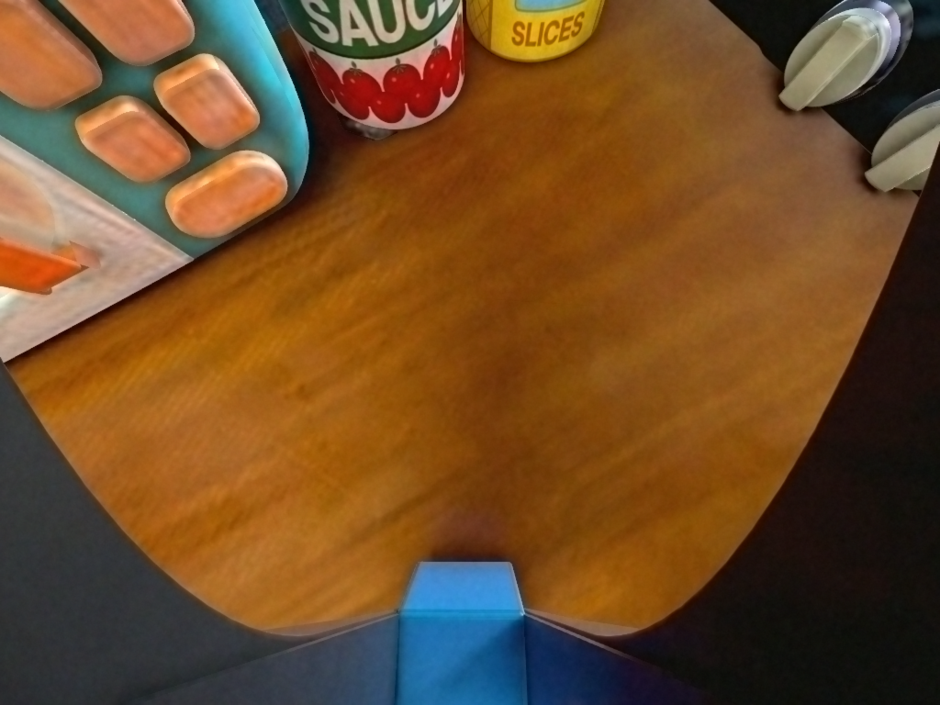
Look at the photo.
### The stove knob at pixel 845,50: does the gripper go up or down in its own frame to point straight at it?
up

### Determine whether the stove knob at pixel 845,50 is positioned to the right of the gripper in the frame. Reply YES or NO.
YES

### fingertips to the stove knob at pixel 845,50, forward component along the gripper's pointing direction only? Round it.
2 inches

